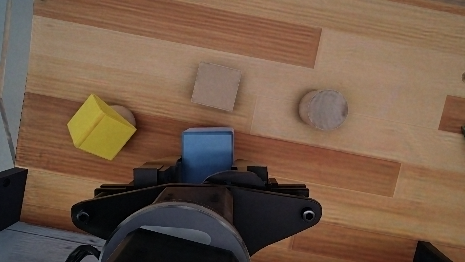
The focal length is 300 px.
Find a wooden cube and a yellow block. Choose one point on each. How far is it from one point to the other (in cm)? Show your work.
Wooden cube: pixel (222, 90), depth: about 21.2 cm
Yellow block: pixel (89, 135), depth: about 19.5 cm
Gap across the image: about 9.0 cm
Depth gap = 21.2 - 19.5 = 1.7 cm
Total distance = sqrt(gap across the image^2 + depth gap^2) = sqrt(9.0^2 + 1.7^2) = 9.2 cm
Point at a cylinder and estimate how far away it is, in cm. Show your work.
Pixel: (326, 104)
Opposite edges: (298, 109), (348, 109)
Apparent size = 348 - 298 = 50 px
Actual size: about 3.8 cm
Distance = focal length * actual size / apparent size = 300 * 3.8 / 50 = 22.8 cm
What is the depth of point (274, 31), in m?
0.24
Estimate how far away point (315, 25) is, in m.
0.24
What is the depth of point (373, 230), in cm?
25.2
